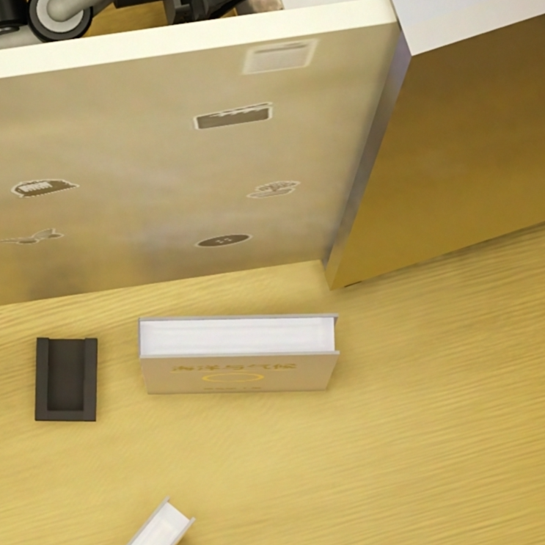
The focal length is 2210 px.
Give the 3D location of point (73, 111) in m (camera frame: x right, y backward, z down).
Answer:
(-0.117, -1.299, -0.095)

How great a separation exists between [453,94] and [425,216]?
1.408 ft

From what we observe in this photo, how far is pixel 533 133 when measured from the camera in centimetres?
153.7

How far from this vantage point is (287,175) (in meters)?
1.583

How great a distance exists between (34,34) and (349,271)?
0.339 metres

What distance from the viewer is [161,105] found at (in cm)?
131.8

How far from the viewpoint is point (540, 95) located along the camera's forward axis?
1411mm

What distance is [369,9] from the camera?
47.72 inches

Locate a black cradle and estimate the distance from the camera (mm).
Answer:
(67,374), 2085 mm

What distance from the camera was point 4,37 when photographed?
190.6 centimetres

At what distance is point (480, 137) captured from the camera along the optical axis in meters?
1.485

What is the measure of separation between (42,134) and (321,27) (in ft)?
0.724

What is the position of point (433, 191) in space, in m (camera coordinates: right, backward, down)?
(0.119, -1.641, -0.060)

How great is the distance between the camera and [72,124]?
1.331 m

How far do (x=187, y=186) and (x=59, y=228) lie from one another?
13.1 centimetres

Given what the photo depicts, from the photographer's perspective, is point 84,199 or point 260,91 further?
point 84,199

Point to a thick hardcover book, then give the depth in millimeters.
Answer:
(216, 345), 1850 millimeters

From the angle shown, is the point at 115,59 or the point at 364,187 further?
the point at 364,187

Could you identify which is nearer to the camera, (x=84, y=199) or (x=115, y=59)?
(x=115, y=59)
